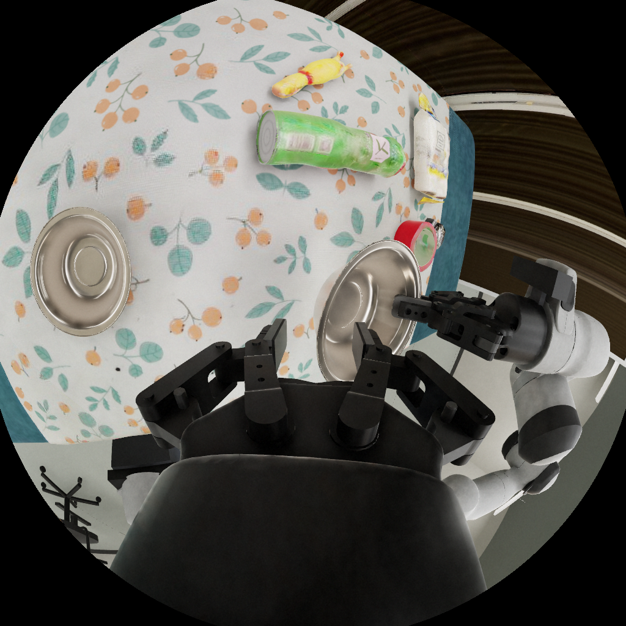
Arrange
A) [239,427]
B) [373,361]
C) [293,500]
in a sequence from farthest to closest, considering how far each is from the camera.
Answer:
1. [373,361]
2. [239,427]
3. [293,500]

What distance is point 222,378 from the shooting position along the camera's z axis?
10.8 centimetres

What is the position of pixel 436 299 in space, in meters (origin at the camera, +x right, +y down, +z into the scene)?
(0.128, -0.014, 0.208)

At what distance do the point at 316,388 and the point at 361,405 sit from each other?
0.02m

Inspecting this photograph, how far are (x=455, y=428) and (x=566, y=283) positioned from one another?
19.6 cm

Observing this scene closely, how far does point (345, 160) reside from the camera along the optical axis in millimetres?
228

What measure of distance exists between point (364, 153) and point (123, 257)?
29.4 cm

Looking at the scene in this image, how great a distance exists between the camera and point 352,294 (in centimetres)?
21.2

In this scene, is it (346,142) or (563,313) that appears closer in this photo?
(563,313)

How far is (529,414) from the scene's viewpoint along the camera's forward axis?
173 millimetres

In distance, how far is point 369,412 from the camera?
0.06m

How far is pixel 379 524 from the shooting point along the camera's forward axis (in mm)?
17

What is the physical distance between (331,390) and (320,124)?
0.25m

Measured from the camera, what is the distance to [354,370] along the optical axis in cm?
19.5

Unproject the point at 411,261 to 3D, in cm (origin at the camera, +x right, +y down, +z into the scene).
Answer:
(8.6, -4.5, 18.1)

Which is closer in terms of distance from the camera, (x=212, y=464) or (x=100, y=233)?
(x=212, y=464)

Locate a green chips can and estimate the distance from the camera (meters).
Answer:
[370, 155], 0.234 meters

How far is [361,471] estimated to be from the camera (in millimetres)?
25

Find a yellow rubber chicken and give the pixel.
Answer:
(320, 68)
